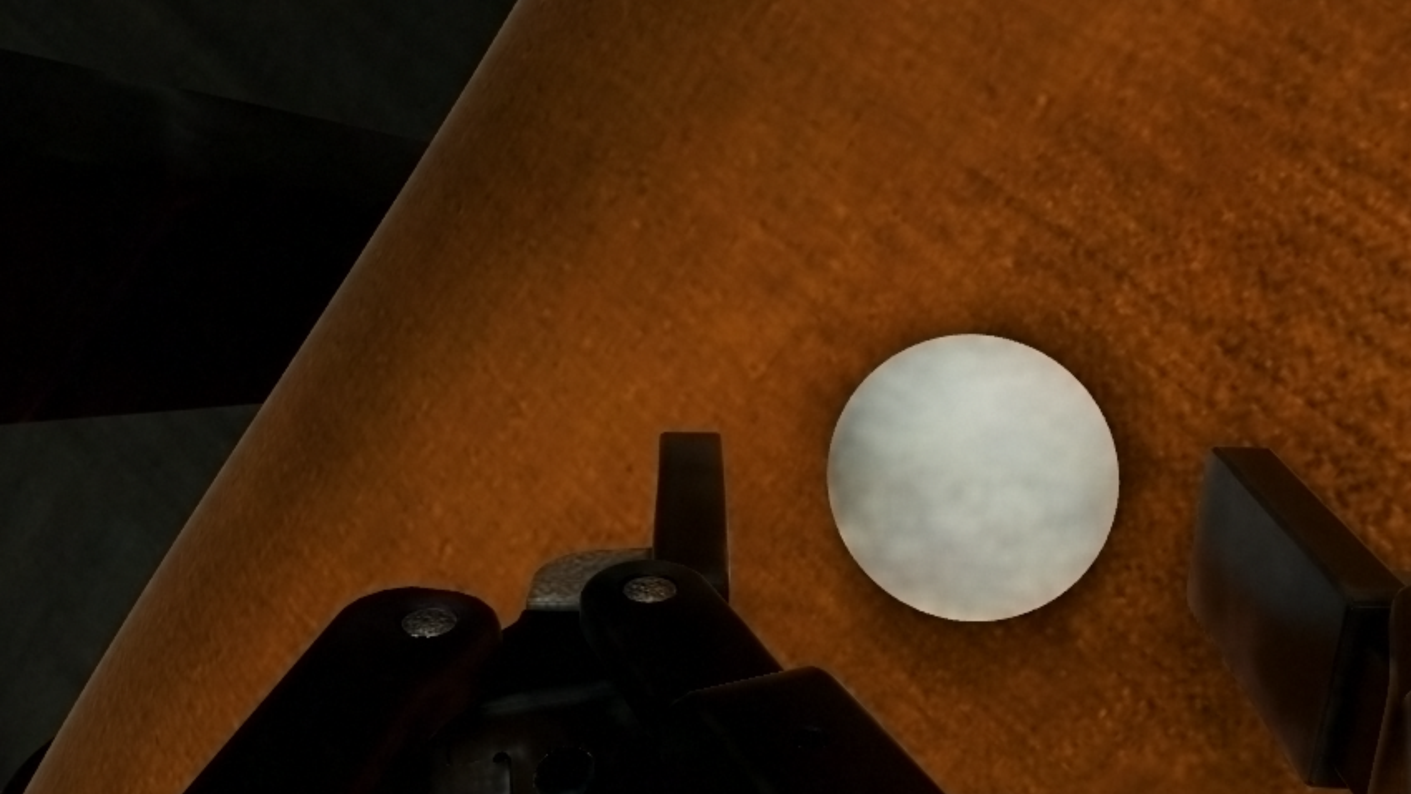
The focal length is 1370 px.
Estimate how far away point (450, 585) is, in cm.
23.9
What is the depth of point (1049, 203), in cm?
19.5
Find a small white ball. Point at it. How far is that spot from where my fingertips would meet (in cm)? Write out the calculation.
Where the fingertips would meet: pixel (951, 498), depth ≈ 17.0 cm
Small white ball: pixel (993, 432), depth ≈ 16.2 cm
Forward = object depth - fingertip depth = 16.2 - 17.0 = -0.8 cm
Right of the fingertips ≈ 0.3 cm
Down from the fingertips ≈ -0.9 cm
Straight-line distance = sqrt(forward^2 + right^2 + down^2) = sqrt((-0.8)^2 + 0.3^2 + (-0.9)^2) = 1.2 cm
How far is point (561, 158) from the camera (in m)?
0.238
